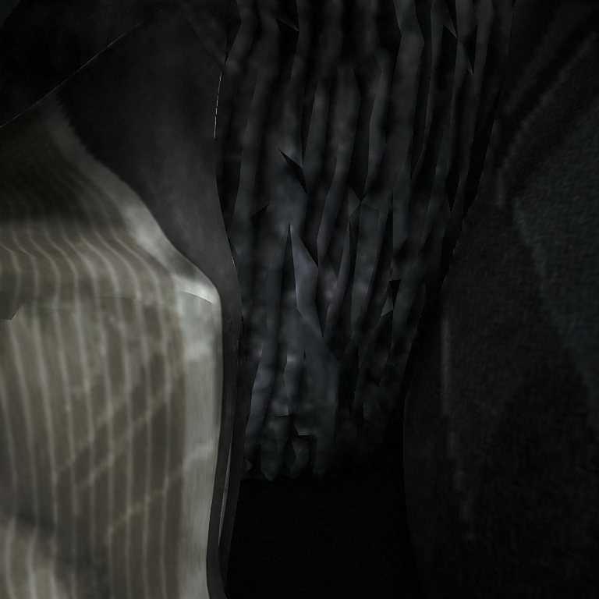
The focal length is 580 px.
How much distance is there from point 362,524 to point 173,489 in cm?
13.7

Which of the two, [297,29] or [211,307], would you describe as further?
[297,29]

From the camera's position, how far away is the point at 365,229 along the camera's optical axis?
9.10 inches

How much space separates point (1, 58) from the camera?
26.6cm

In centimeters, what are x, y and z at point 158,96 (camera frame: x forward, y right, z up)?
(19.5, -4.7, 6.8)

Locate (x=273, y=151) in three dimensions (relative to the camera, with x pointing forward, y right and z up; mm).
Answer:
(220, -10, 56)

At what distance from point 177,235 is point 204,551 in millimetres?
87

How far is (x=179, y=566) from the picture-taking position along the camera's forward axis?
0.15 metres

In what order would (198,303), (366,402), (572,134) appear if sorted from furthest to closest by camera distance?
(366,402)
(572,134)
(198,303)

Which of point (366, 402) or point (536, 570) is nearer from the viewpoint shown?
point (536, 570)

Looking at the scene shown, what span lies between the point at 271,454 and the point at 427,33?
7.54 inches

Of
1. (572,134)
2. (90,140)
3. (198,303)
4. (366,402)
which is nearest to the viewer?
(198,303)

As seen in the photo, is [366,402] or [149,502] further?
[366,402]

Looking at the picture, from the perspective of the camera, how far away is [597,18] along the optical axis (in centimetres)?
23.5

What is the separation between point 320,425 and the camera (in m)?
0.27

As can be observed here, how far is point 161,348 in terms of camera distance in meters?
0.15

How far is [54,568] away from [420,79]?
0.19 metres

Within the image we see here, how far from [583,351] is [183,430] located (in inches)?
4.46

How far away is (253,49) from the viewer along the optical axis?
210mm

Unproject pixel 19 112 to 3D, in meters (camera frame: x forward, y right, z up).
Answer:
(0.241, -0.116, 0.077)

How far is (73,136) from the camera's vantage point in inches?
7.33

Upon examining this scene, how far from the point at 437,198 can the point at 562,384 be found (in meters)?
0.09

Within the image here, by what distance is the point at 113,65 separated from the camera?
0.638ft
